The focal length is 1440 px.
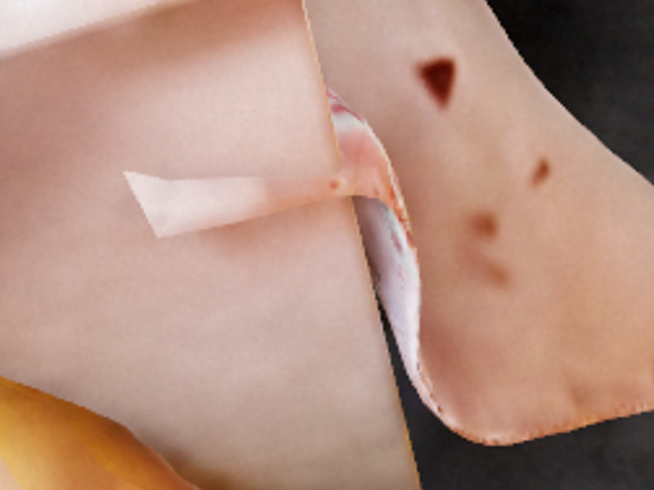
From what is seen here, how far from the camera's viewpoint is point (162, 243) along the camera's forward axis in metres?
0.314

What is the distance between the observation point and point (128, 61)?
0.862 ft

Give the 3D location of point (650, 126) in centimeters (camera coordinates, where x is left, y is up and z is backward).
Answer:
(-21.1, 7.7, -94.9)

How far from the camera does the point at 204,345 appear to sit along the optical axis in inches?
14.01

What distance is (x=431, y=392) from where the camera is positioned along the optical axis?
0.387 metres

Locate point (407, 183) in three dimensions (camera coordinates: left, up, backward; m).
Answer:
(-0.023, 0.017, -0.408)

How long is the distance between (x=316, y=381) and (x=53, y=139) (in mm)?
135

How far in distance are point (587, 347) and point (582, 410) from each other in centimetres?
2.0

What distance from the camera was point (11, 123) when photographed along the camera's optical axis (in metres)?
0.269

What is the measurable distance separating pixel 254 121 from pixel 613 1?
2.505 feet

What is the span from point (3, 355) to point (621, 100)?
0.693m

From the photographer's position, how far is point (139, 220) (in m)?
0.305

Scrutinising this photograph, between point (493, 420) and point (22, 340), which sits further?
point (493, 420)

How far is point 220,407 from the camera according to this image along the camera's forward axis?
0.386 m

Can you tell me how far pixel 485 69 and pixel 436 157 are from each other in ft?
0.120

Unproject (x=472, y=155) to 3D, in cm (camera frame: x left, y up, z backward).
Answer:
(-4.2, 2.6, -41.8)

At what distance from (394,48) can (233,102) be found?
0.131m

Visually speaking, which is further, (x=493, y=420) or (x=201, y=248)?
(x=493, y=420)

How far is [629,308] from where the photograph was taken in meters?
0.461

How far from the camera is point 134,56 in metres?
0.262
